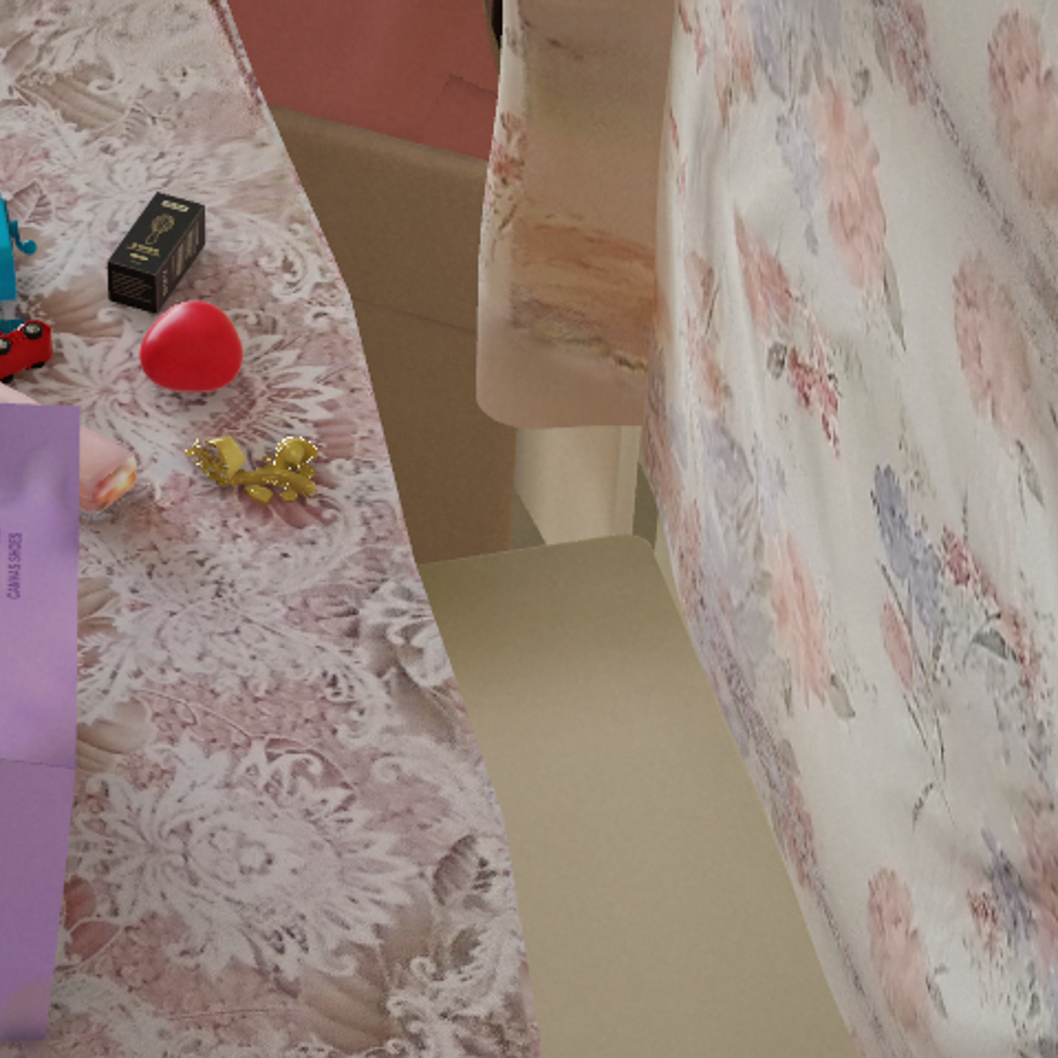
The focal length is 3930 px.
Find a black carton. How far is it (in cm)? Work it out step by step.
Position in the image: (150, 263)
Opposite edges: (121, 303), (192, 200)
Size in the image = sqrt((192 - 121)**2 + (303 - 200)**2) = 125 px
Real size ~ 9.3 cm
Distance from the camera = focal length * real size / size in the image = 3930 * 9.3 / 125 = 292.4 cm
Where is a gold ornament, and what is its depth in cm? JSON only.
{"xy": [228, 448], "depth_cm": 264.0}
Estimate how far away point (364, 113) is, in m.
3.259
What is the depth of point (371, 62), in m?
3.257
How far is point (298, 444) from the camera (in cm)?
265.2
